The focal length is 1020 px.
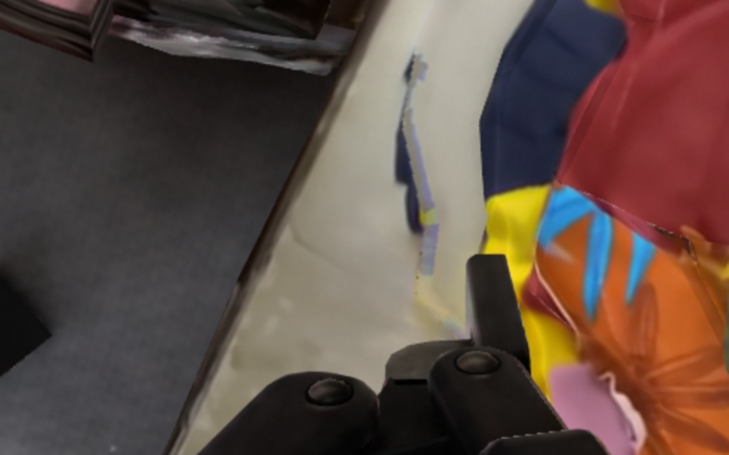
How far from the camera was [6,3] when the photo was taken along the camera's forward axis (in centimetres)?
48.3

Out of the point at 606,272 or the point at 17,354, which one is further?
the point at 17,354

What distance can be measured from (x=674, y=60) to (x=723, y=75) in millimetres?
12

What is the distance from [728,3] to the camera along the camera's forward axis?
238 millimetres

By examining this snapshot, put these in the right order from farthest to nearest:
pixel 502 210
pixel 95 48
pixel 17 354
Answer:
1. pixel 17 354
2. pixel 95 48
3. pixel 502 210

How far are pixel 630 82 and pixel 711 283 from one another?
5.3 centimetres

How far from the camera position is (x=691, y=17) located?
239 mm

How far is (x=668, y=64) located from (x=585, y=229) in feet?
0.149

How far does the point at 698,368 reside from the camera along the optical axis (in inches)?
9.92

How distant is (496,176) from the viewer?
0.261m

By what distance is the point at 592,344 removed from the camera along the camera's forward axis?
0.264 m

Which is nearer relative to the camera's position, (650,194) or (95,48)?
(650,194)

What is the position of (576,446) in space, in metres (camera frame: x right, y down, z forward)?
(0.020, 0.021, 0.097)

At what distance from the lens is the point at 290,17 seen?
533 millimetres

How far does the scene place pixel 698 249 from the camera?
0.807ft

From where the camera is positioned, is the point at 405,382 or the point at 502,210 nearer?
the point at 405,382

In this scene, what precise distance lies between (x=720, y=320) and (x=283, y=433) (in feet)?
0.554

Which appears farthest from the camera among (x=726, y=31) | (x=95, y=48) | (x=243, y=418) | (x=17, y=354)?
(x=17, y=354)

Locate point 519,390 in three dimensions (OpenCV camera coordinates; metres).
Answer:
(0.018, 0.019, 0.115)

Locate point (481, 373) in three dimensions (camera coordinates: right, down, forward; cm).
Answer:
(1.4, 1.7, 11.9)

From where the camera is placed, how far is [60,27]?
48.8 cm

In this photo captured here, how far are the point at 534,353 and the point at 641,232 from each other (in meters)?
0.043

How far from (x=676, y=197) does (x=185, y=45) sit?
341 millimetres
